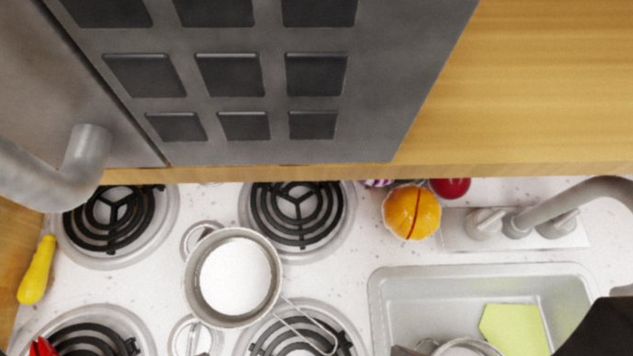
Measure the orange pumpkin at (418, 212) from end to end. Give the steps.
True size: about 6.1 cm
Edge pixels: (382, 212), (441, 212)
Size in the image = 441 - 382 = 59 px
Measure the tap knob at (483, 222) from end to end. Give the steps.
True size: about 3.5 cm
Edge pixels: (482, 241), (484, 208)
Size in the image = sqrt((484 - 482)^2 + (241 - 208)^2) = 33 px
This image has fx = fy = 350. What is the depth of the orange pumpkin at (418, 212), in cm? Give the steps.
Distance = focal length * true size / size in the image = 350 * 6.1 / 59 = 36.2 cm
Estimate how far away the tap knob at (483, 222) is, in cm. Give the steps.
Distance = focal length * true size / size in the image = 350 * 3.5 / 33 = 37.1 cm
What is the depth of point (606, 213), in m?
0.423
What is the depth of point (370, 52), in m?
0.075
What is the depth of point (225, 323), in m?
0.352
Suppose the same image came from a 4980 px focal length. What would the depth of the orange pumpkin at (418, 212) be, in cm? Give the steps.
Distance = focal length * true size / size in the image = 4980 * 6.1 / 59 = 514.9 cm
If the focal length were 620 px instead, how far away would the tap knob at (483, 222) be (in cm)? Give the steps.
Distance = focal length * true size / size in the image = 620 * 3.5 / 33 = 65.8 cm
